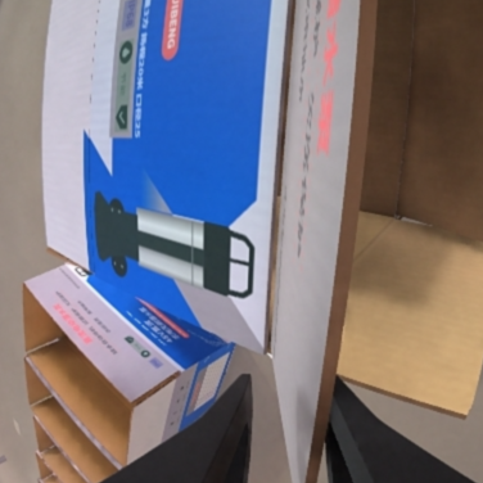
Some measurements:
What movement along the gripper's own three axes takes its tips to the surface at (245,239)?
Left: 2.2 cm, up: 1.3 cm and forward: 9.9 cm

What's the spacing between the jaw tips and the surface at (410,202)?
29.4 cm

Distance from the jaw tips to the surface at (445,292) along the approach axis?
13.6 cm

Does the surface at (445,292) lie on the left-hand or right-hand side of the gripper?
Right

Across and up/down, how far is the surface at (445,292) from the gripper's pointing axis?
Right: 10.8 cm and down: 3.9 cm

